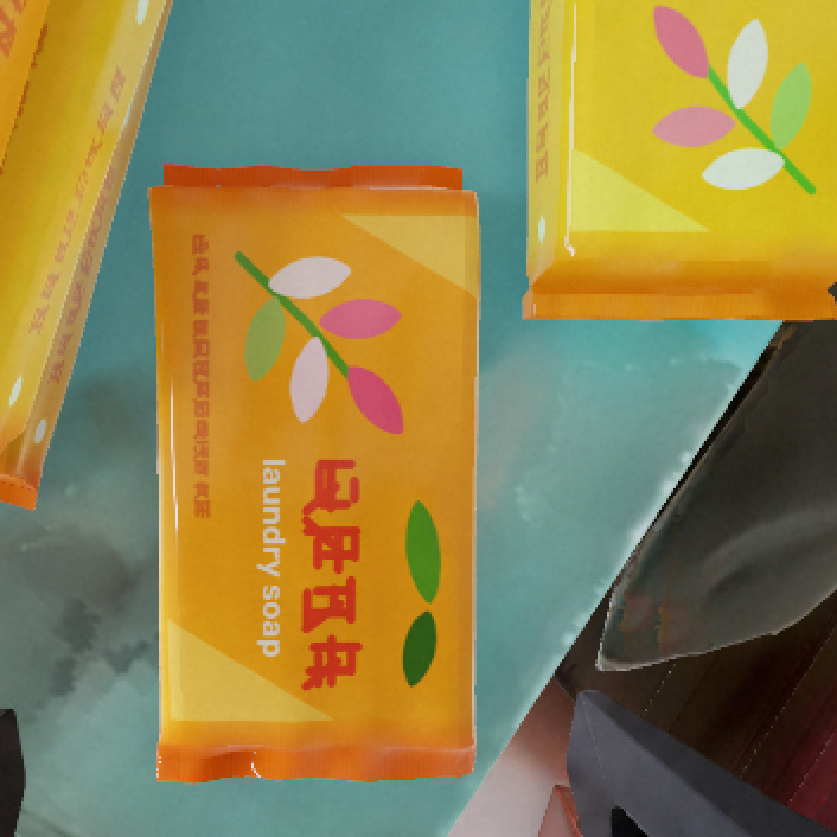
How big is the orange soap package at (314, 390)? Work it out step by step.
True size ≈ 12.8 cm
Opposite edges: (314, 171), (314, 777)
Size in the image = 777 − 171 = 606 px
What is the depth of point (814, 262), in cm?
15.3
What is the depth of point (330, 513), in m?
0.151
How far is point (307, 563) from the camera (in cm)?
15.2
